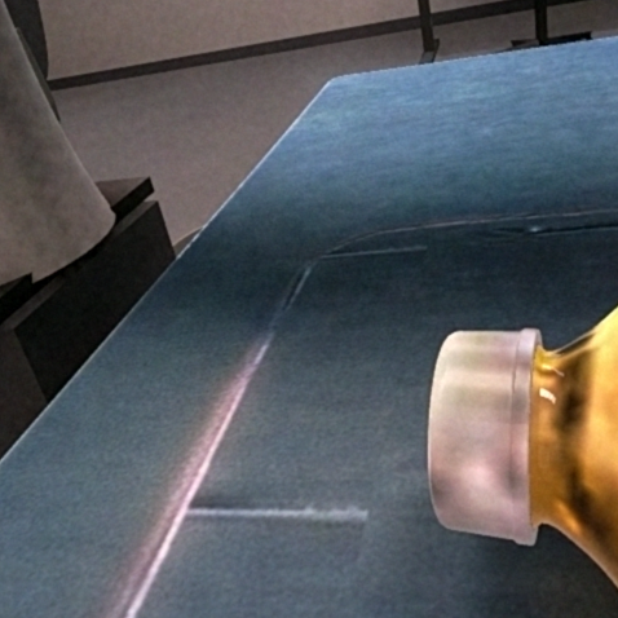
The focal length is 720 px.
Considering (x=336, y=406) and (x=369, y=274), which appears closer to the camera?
(x=336, y=406)

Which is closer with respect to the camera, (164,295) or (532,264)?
(532,264)

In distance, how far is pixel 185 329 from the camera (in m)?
0.27

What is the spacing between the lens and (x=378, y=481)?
18.3 cm

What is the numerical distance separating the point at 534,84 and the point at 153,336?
1.065 feet

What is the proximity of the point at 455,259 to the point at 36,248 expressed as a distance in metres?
0.19

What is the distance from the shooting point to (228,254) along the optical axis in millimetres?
327

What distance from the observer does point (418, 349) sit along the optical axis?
0.754 ft

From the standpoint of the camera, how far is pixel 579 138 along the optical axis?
0.36 meters

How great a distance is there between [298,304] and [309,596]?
0.432 feet

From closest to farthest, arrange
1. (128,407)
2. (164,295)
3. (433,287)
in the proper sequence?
(128,407) → (433,287) → (164,295)

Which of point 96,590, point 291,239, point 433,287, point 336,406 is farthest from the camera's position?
point 291,239

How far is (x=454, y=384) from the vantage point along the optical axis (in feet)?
0.42

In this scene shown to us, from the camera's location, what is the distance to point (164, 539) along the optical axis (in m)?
0.18

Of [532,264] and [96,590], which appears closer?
[96,590]

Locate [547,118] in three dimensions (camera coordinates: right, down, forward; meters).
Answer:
(0.134, -0.108, 0.403)

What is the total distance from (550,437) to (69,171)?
11.82 inches

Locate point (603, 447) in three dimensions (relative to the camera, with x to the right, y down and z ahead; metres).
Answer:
(0.047, 0.022, 0.115)

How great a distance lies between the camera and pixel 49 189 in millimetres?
344

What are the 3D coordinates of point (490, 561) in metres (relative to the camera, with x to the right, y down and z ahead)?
(0.039, 0.054, 0.155)

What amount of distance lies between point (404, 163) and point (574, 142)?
3.41 inches

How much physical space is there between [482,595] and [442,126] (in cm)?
33.1

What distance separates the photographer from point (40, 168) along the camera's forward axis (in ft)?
1.12
